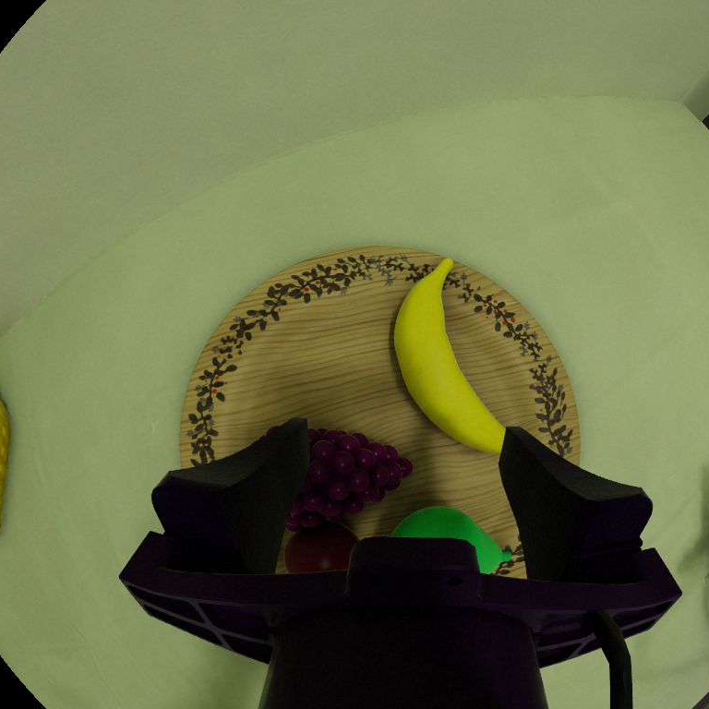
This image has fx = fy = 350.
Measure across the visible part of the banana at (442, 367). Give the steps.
Real size ≈ 11.5 cm
Opposite edges: (416, 283), (467, 445)
Size in the image = sqrt((467 - 416)^2 + (445 - 283)^2) = 170 px
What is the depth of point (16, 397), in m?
0.213
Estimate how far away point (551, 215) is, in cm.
30.5
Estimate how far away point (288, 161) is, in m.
0.293
